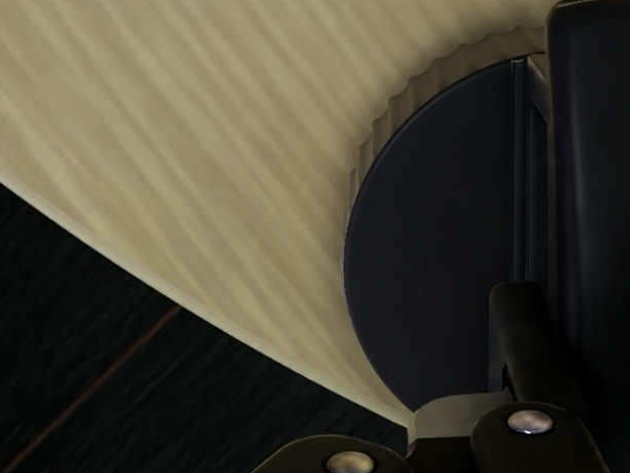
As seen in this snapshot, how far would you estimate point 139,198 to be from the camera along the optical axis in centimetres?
21.7

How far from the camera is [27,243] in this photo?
3.178ft

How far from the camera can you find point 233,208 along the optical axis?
216mm

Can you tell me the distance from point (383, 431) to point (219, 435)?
133 millimetres

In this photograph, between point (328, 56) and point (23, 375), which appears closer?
point (328, 56)

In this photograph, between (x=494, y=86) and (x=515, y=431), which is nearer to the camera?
(x=515, y=431)

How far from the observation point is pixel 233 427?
101.3 centimetres

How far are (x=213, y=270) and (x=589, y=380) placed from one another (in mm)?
90

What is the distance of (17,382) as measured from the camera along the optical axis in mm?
1011

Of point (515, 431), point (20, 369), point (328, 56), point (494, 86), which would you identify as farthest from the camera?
point (20, 369)

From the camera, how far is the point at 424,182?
18.7 cm

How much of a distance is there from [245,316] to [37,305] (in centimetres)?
79.1

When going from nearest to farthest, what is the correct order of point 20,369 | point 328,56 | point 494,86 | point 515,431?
point 515,431
point 494,86
point 328,56
point 20,369

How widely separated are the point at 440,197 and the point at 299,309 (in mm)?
45

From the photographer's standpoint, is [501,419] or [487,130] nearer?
[501,419]

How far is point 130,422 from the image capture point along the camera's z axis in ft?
3.34

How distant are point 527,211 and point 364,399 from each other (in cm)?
5.8

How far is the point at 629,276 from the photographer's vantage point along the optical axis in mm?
143

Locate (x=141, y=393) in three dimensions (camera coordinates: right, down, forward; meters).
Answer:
(-0.138, 0.125, 1.007)

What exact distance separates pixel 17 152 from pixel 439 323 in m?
0.08

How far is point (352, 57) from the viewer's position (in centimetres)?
20.6

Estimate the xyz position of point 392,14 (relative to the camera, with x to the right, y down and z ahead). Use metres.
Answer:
(0.013, -0.036, 0.203)

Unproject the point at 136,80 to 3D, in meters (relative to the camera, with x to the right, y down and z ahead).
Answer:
(-0.030, -0.026, 0.209)
